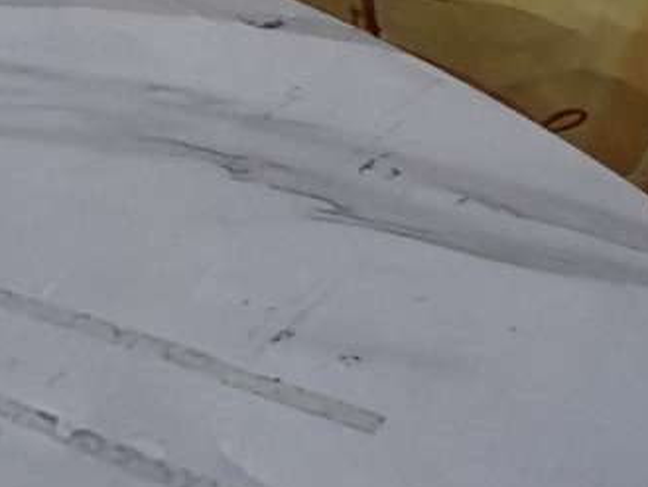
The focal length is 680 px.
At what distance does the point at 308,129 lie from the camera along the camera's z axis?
0.354 metres

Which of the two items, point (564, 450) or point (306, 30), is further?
point (306, 30)

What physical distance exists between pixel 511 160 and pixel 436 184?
0.160 feet

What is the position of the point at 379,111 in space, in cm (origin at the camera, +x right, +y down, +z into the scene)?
(3.0, -7.2, 36.8)

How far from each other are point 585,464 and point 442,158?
17.0cm

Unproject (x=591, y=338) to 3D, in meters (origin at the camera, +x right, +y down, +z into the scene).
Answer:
(0.115, 0.037, 0.275)

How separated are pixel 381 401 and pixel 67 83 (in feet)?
0.874

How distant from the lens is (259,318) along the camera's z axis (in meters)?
0.271

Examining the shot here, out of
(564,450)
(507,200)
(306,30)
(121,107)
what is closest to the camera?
(564,450)

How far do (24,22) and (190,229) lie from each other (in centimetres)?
25.0

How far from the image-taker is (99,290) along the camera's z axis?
0.909 feet

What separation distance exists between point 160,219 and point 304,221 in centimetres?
6.5

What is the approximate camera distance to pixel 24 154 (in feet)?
1.102

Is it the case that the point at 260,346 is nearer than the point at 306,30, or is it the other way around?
the point at 260,346

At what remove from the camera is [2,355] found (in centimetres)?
25.3

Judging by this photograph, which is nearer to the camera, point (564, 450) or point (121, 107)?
point (564, 450)

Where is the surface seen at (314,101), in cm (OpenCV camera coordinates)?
(-0.5, -7.8, 37.1)

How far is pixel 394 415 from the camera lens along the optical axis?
24.5 centimetres

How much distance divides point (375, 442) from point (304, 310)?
64 millimetres

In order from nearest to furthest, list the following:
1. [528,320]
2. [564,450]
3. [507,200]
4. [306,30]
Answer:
[564,450], [528,320], [507,200], [306,30]

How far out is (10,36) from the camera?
1.380 ft

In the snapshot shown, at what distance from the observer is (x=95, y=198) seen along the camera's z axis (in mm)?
314

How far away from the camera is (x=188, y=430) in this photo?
236 millimetres
